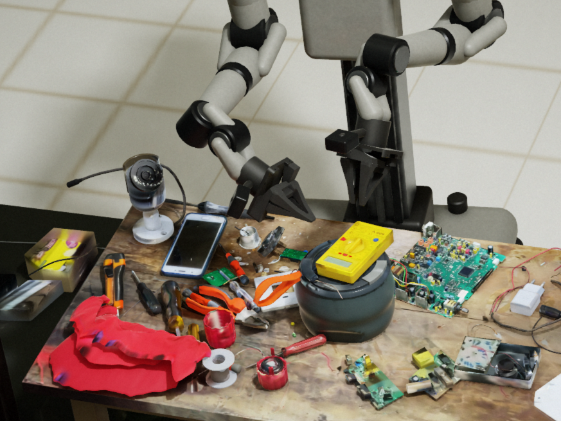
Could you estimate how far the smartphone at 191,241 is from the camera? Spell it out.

Four hundred nineteen centimetres.

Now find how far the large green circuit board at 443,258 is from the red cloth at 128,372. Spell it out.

Fifty-nine centimetres.

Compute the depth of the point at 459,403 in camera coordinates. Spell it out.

Three hundred eighty-one centimetres.

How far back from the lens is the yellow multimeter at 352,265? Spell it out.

Three hundred eighty-nine centimetres.

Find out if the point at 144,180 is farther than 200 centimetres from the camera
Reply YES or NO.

YES.

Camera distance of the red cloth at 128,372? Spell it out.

Three hundred ninety-two centimetres.

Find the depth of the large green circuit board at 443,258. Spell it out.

Four hundred ten centimetres.

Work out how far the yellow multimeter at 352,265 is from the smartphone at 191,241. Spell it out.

Forty-one centimetres.

